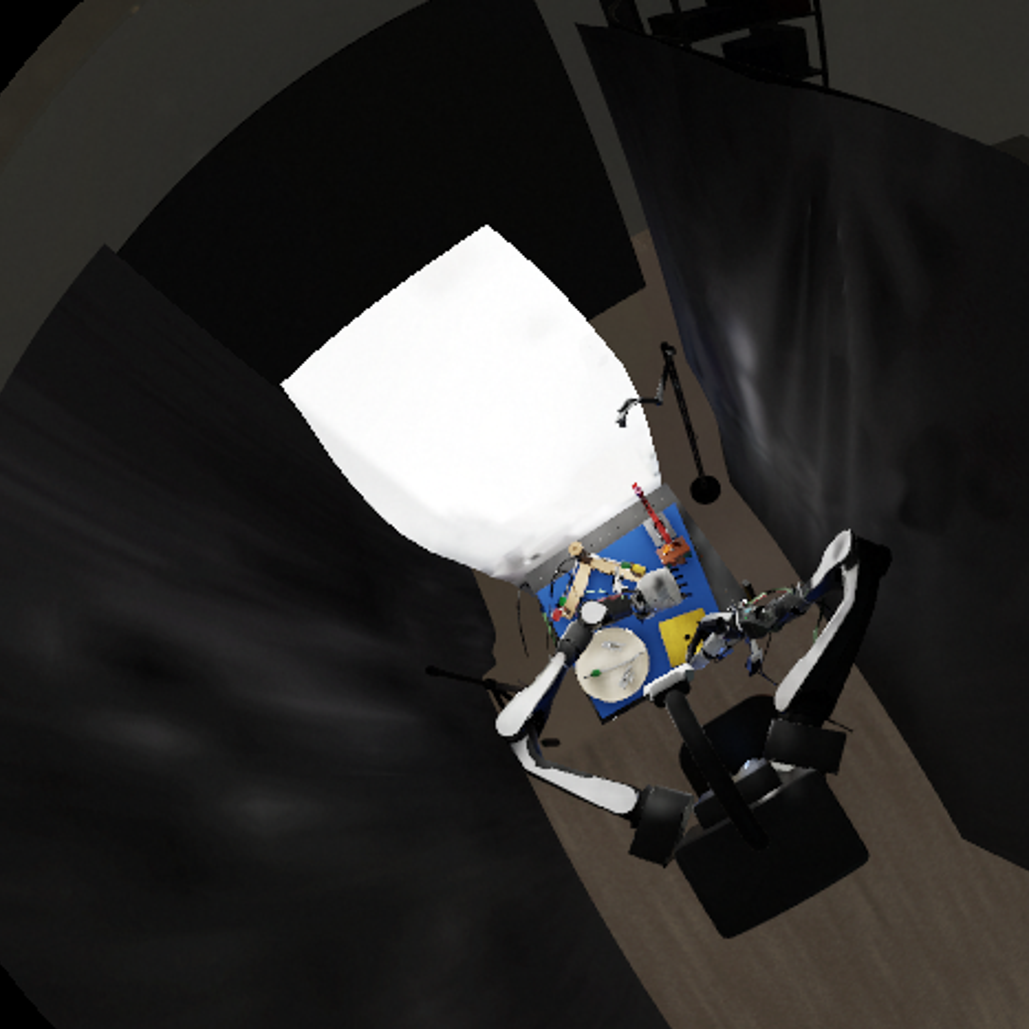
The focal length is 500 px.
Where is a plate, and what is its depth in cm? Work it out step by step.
Location: (587, 662)
Edge pixels: (595, 696), (634, 632)
Size in pixels = sqrt((634 - 595)^2 + (696 - 632)^2) = 75 px
True size: about 19.7 cm
Depth = focal length * true size / size in pixels = 500 * 19.7 / 75 = 131.3 cm
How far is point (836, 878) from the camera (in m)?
0.576
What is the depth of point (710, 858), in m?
0.652
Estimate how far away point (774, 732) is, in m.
0.754
